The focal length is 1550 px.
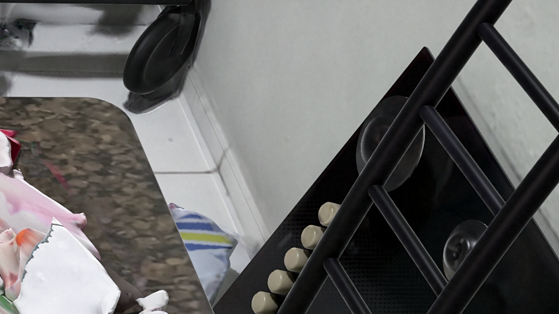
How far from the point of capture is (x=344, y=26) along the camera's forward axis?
92.06 inches

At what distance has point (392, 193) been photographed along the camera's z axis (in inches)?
79.13

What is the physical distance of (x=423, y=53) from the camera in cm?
203.1

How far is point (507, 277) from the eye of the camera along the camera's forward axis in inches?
71.86

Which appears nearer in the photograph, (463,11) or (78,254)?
(78,254)

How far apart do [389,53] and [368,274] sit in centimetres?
36.6

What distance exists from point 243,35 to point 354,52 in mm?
414

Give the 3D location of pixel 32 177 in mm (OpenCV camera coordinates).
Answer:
(-228, 19, 1430)

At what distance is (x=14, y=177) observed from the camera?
4.183ft

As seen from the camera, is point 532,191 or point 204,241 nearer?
point 532,191

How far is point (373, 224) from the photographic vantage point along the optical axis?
6.637 ft

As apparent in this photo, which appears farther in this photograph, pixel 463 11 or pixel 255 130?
pixel 255 130

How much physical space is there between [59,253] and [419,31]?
40.43 inches

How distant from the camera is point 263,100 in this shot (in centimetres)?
260.1

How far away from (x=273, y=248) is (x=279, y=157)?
0.401 metres

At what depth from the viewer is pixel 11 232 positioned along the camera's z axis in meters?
1.226

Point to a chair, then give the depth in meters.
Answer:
(345, 228), 1.468 meters

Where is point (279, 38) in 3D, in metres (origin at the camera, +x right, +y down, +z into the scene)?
(0.000, -0.194, 2.547)
